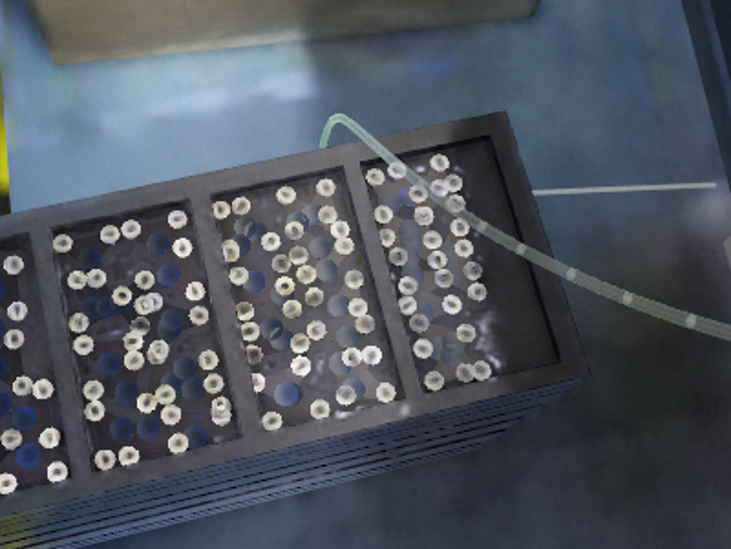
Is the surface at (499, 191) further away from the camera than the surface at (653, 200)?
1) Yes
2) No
2) No
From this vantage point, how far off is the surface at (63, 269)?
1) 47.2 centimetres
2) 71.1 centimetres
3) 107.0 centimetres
2) 71.1 centimetres
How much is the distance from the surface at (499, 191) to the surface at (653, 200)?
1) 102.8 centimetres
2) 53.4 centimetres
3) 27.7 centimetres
2) 53.4 centimetres
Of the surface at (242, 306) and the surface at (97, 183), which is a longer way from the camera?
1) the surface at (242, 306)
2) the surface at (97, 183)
2) the surface at (97, 183)
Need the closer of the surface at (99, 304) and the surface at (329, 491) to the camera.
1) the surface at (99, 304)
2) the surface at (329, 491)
1) the surface at (99, 304)
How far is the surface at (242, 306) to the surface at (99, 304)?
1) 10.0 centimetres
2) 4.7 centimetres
1) 10.0 centimetres
